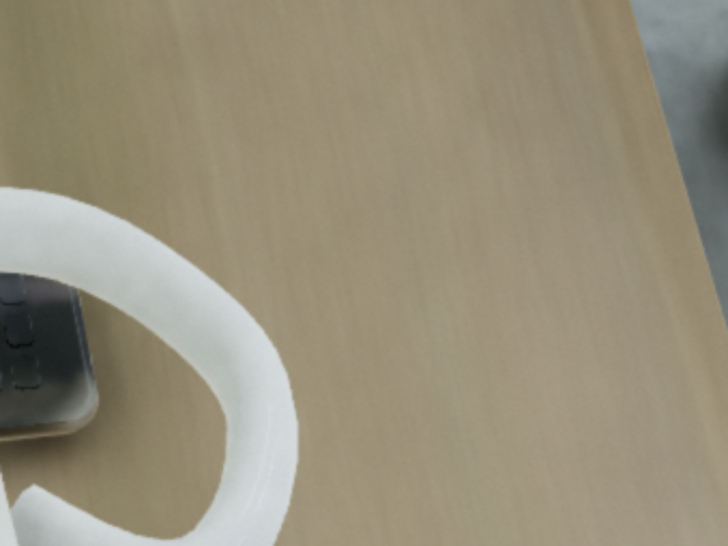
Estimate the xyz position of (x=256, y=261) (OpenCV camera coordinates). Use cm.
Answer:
(-2.5, -0.3, 74.5)

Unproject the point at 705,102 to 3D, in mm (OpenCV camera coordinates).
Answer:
(144, -72, 1351)

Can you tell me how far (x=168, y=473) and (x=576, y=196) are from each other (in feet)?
0.417

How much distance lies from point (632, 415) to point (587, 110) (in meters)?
0.086

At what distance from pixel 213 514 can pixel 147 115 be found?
1.384 ft

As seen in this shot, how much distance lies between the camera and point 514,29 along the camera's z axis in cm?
79.4

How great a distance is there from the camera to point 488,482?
722 mm

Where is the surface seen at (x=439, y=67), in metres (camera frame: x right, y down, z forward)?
(0.018, -0.050, 0.784)

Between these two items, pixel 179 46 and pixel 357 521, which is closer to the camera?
pixel 357 521

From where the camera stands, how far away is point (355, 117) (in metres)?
0.772

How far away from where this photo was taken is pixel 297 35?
78.3 centimetres

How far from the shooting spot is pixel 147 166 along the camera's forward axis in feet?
2.477

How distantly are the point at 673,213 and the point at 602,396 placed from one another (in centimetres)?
5.6

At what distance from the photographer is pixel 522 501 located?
2.366 feet

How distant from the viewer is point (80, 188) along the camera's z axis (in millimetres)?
749

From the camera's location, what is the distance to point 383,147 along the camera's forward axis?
2.521 ft

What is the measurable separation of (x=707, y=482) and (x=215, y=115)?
5.77 inches

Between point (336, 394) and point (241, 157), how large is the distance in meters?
0.067

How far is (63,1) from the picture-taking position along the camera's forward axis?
0.778 metres
